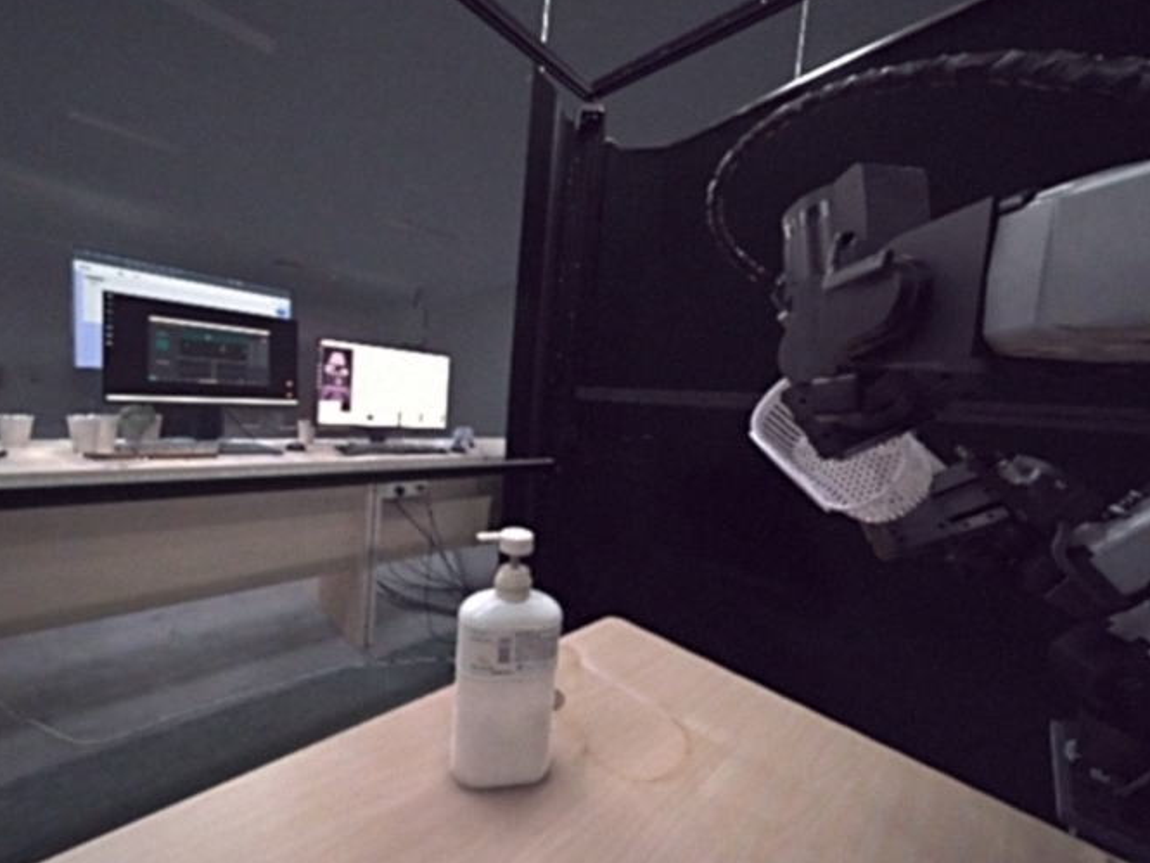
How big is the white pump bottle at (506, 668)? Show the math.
Actual size ≈ 17.6 cm
Edge pixels: (500, 785), (510, 603)
Size in pixels = √((510 − 500)² + (785 − 603)²) = 182 px
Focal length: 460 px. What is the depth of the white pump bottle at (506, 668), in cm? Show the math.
Depth = focal length × actual size / size in pixels = 460 × 17.6 / 182 = 44.5 cm
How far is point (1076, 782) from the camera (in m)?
0.471
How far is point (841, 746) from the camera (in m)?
0.533
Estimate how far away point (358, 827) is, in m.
0.393
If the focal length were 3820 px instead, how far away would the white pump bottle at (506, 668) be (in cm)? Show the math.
Depth = focal length × actual size / size in pixels = 3820 × 17.6 / 182 = 369.4 cm
